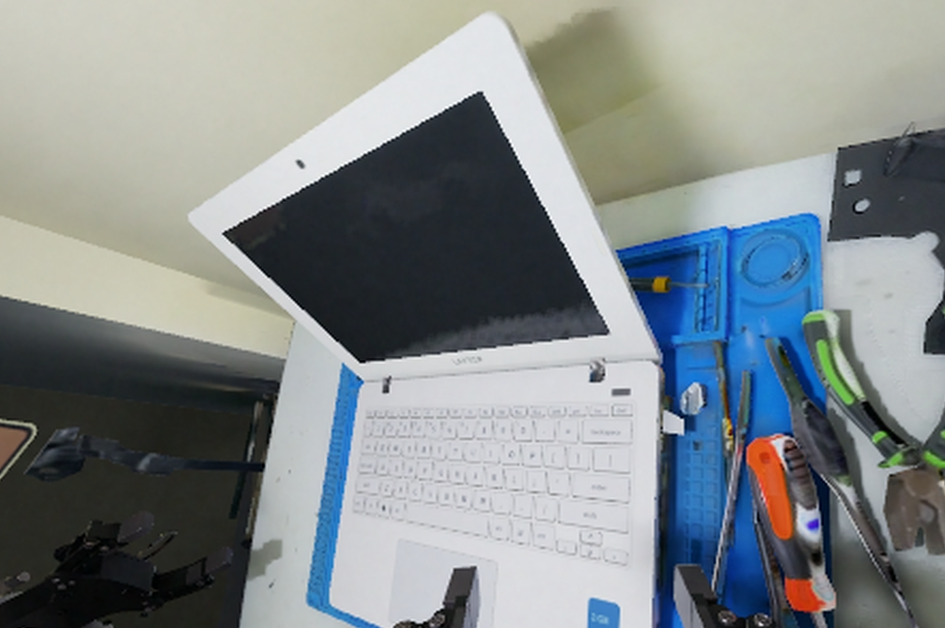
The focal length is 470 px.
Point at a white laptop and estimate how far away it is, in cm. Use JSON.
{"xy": [473, 189], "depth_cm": 23.0}
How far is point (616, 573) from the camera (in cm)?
26.5
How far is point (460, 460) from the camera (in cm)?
35.1
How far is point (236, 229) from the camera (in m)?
0.328
